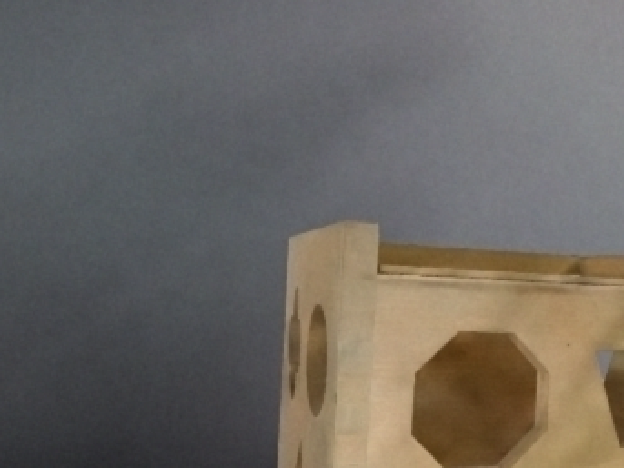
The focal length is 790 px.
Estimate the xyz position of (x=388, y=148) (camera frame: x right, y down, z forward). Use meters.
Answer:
(0.053, -0.056, 0.530)

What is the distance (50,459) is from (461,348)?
266 mm

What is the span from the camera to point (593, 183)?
54.9cm

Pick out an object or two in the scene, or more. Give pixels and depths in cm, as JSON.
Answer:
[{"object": "wooden shape sorter box", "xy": [384, 357], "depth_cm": 20.7}]

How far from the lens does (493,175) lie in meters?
0.539

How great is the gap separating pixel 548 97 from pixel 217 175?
22.8 centimetres

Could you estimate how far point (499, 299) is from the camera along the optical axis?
0.690 feet

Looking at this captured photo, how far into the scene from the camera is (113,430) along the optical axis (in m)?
0.503

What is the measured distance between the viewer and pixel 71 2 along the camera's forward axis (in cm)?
50.8

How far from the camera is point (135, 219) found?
0.508 m

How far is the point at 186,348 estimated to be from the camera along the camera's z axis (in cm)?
50.9

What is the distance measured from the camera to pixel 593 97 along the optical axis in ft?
1.809

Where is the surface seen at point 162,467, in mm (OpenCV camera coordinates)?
(-81, 138, 505)
